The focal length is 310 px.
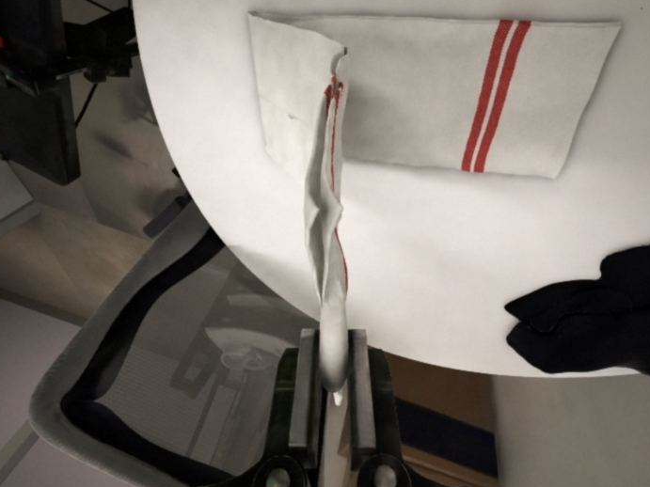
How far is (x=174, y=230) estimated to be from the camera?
0.559 m

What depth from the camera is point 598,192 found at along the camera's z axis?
31.8cm

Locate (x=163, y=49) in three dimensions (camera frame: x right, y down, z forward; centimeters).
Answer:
(-18.0, -21.8, 34.6)

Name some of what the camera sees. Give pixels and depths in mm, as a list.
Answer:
- black cloth [575,330]: 431 mm
- white towel [372,114]: 325 mm

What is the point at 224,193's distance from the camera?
47.6cm

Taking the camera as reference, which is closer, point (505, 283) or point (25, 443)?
point (505, 283)

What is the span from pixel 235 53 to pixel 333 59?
22.3 cm

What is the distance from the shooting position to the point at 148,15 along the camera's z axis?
325 mm

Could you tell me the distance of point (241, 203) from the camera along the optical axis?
0.482 meters

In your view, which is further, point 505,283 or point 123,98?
point 123,98

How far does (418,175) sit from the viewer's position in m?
0.365

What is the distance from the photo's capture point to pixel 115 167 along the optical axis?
161.9 centimetres

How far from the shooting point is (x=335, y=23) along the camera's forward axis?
0.275m

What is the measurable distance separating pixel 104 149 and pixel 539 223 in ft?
6.052

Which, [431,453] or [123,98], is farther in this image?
[123,98]

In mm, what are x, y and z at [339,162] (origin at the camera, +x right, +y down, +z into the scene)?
(9, -48, 178)

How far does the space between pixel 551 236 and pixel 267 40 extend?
39.2 cm

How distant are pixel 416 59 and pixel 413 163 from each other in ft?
0.356
